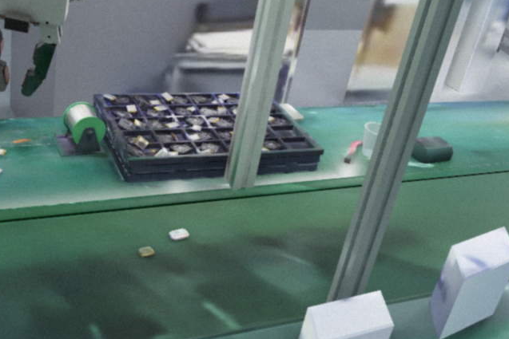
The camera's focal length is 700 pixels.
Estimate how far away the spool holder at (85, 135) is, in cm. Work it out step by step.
True size ~ 11.2 cm
Edges: (75, 103), (79, 155)
Apparent size = sqrt((79 - 75)**2 + (155 - 103)**2) = 52 px
Distance = focal length * true size / apparent size = 700 * 11.2 / 52 = 150.8 cm
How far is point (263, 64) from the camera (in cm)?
130.2
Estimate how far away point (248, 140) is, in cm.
138.1
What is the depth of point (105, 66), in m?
2.533
